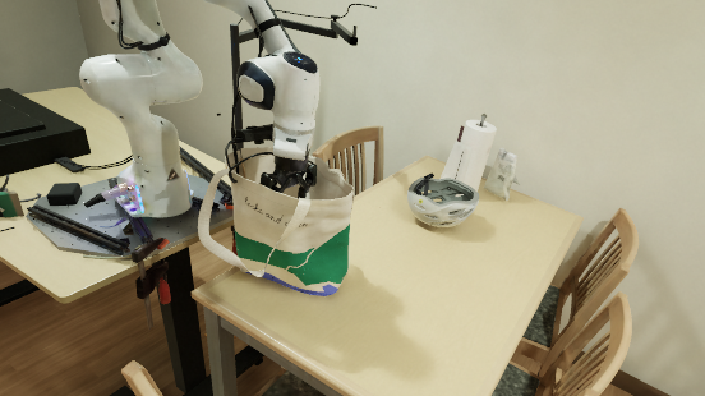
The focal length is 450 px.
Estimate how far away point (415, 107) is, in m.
2.102
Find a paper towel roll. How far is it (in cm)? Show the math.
Pixel: (470, 161)
Edges: (453, 146), (487, 158)
Size in pixels = √((487 − 453)² + (158 − 146)²) = 36 px
Physical size ≈ 13.9 cm
Distance from the camera = focal length × physical size / size in pixels = 450 × 13.9 / 36 = 173.8 cm
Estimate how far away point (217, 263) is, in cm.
240.3
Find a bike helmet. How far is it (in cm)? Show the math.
Pixel: (427, 208)
Edges: (407, 190), (472, 212)
Size in pixels = √((472 − 407)² + (212 − 190)²) = 69 px
Physical size ≈ 23.6 cm
Distance from the camera = focal length × physical size / size in pixels = 450 × 23.6 / 69 = 153.9 cm
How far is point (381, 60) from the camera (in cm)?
208.9
